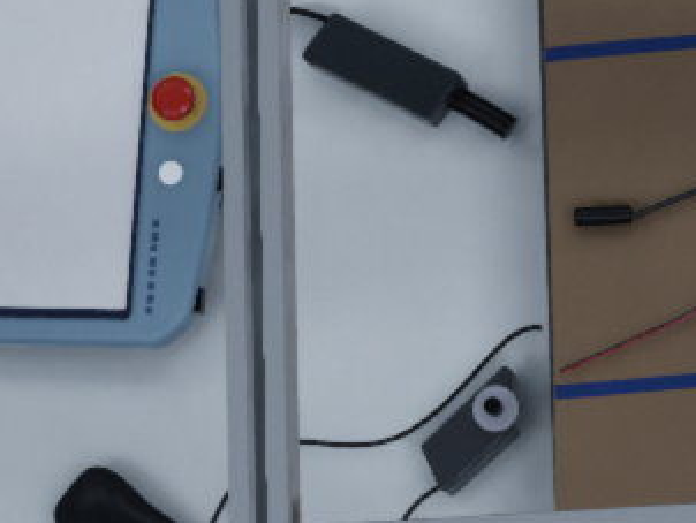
Can you measure the point at 141,220 to the point at 540,445 in feet? Round it.
Answer:
Just about 1 foot.
What's the distance to the black cable connector at 618,213 from the camera position in feet? Round it.
Answer:
Depth: 10 feet.
Guess how far the power brick at 411,91 is from the lens. Answer in feet. Round it.
Answer:
Maybe 11 feet.
Checking: how far is the dark grey control box at 473,431 from my camera right now in feet? Round it.
Answer:
The depth is 10 feet.
What's the z-distance of the point at 141,220 from the camera in feet? Round it.
Answer:
The depth is 11 feet.
